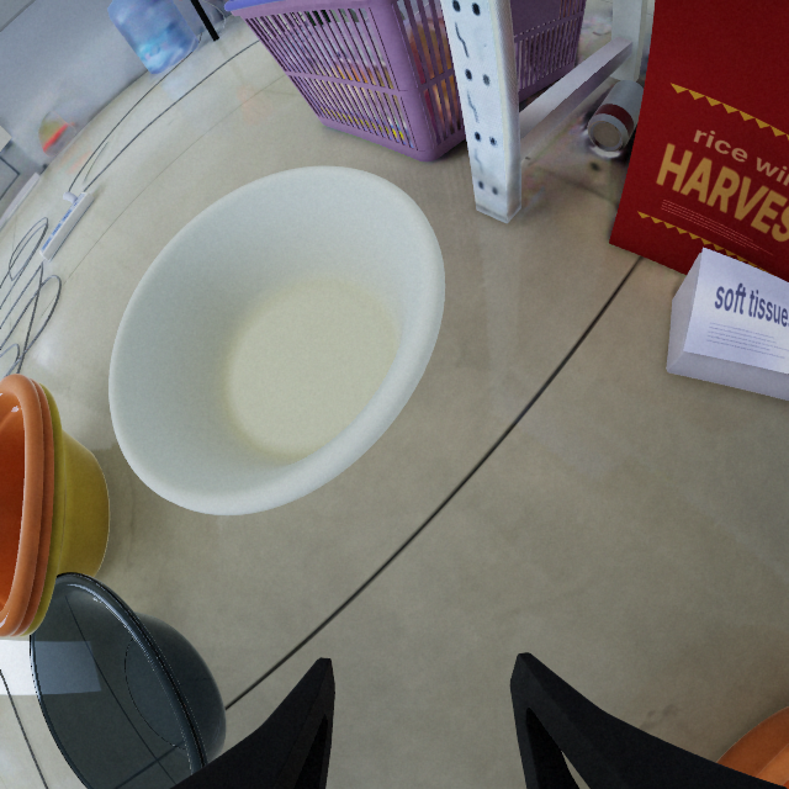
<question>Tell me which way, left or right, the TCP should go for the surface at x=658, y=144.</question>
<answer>right</answer>
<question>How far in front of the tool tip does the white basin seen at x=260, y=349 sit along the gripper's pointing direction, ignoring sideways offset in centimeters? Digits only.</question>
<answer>31.6</answer>
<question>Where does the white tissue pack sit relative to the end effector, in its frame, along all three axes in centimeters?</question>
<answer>right 23.8, up 10.2, forward 16.7</answer>
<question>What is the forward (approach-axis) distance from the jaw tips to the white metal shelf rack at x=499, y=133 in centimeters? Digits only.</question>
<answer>23.2</answer>
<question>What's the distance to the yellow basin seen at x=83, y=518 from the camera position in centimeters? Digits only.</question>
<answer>31.5</answer>
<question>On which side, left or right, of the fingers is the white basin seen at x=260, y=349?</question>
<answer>left</answer>
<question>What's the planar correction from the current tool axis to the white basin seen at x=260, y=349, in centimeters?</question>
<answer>left 14.2, up 5.7</answer>
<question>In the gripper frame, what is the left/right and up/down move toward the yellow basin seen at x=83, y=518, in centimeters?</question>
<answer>left 33.4, down 10.1</answer>
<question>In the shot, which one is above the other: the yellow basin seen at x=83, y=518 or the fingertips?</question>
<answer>the yellow basin seen at x=83, y=518</answer>
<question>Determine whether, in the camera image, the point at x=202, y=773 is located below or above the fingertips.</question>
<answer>below</answer>
